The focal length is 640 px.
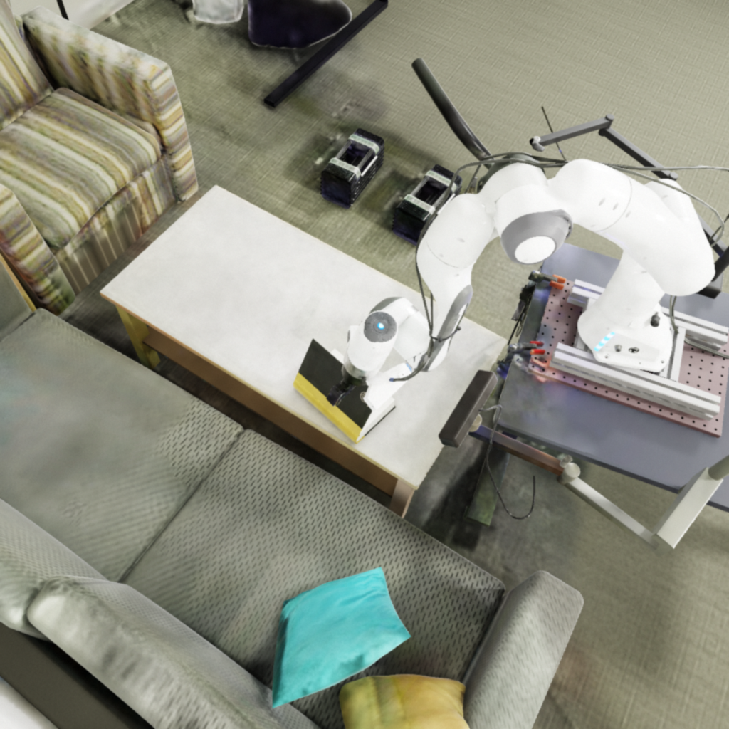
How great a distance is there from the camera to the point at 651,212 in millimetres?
1130

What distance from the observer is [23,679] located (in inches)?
49.76

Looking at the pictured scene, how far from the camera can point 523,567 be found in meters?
2.03

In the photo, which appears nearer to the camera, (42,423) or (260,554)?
(260,554)

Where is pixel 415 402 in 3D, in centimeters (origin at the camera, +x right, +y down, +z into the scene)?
(14.4, 10.8, 180.2)

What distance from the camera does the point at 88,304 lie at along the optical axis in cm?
242.8

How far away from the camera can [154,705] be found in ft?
3.69

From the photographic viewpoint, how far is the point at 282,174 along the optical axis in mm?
2835

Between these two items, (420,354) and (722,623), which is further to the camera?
(722,623)

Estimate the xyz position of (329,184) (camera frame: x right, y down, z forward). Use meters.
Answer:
(-0.148, -0.756, 2.684)

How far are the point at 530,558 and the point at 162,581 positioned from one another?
44.69 inches

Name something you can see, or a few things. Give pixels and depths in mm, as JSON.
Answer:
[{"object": "black rectangular block", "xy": [343, 188], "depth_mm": 2657}, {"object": "teal pillow", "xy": [312, 653], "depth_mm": 1277}]

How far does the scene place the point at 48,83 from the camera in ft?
7.77

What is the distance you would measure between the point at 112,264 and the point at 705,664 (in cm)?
248.1

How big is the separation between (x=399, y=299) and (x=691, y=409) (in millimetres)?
723

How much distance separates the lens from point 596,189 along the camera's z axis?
1.07 metres

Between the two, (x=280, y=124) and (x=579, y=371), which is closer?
(x=579, y=371)

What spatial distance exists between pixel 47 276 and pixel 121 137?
0.57 meters
